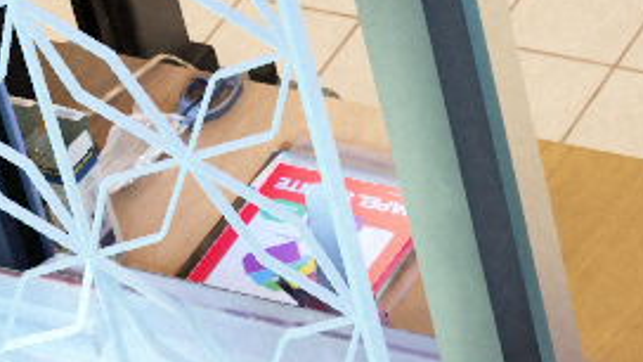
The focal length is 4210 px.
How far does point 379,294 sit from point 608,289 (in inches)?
9.63

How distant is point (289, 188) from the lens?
457.8 cm

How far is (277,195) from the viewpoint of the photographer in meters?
4.57

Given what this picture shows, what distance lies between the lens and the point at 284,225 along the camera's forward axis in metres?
4.53

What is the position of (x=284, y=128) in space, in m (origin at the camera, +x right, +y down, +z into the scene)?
(-0.041, -0.058, 4.685)

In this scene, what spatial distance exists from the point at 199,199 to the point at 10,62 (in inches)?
11.80

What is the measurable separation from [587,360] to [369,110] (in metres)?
0.51

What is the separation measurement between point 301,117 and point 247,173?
0.10m

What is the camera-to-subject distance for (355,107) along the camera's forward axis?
4.69m

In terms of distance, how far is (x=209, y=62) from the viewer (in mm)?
5747

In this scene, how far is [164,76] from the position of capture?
4.80m

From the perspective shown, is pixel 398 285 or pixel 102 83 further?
pixel 102 83

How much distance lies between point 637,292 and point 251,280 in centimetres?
41.6

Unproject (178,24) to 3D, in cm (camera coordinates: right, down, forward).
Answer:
(-19.4, -21.2, 571.6)

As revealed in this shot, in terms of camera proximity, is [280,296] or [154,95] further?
[154,95]

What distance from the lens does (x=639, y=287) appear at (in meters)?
4.37

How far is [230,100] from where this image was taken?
15.511 feet

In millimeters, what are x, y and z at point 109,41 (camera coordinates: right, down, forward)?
(-285, -188, 5661)

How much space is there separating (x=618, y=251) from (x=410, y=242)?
22.5 centimetres

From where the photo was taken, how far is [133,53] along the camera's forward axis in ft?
18.53
